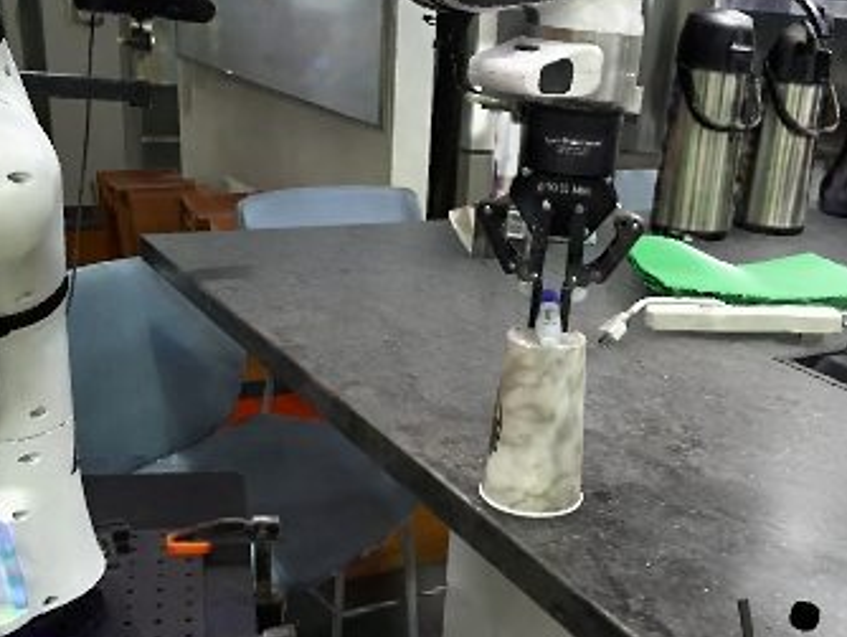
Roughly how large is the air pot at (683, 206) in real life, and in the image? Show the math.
True size ~ 38.2 cm
Edge pixels: (693, 240), (729, 10)
Apparent size = sqrt((729 - 693)**2 + (240 - 10)**2) = 233 px
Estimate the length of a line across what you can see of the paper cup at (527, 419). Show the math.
True size ~ 7.6 cm
Edge pixels: (492, 416), (582, 426)
Apparent size = sqrt((582 - 492)**2 + (426 - 416)**2) = 91 px
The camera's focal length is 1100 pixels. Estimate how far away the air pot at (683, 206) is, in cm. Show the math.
Depth = focal length * true size / apparent size = 1100 * 38.2 / 233 = 180.3 cm
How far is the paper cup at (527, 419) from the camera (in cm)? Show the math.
Depth = focal length * true size / apparent size = 1100 * 7.6 / 91 = 91.9 cm
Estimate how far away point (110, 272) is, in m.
1.74
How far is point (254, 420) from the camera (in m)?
1.95
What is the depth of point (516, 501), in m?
0.93
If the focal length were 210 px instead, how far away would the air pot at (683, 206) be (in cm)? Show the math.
Depth = focal length * true size / apparent size = 210 * 38.2 / 233 = 34.4 cm
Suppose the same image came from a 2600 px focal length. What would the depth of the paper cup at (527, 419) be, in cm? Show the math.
Depth = focal length * true size / apparent size = 2600 * 7.6 / 91 = 217.1 cm
